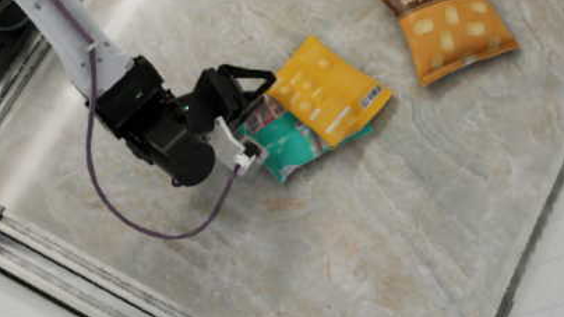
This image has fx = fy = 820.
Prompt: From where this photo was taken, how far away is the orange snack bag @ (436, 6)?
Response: 1141 mm.

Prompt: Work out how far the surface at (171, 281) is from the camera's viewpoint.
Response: 1072 mm.

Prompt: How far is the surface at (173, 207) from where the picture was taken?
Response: 1100 mm.

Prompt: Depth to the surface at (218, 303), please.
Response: 1064 mm.

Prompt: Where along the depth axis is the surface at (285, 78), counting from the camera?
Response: 1106 mm.

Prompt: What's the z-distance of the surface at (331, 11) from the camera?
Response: 1184 mm.

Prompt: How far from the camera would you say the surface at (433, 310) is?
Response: 1064 mm.

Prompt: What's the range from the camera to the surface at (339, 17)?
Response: 1181 mm.

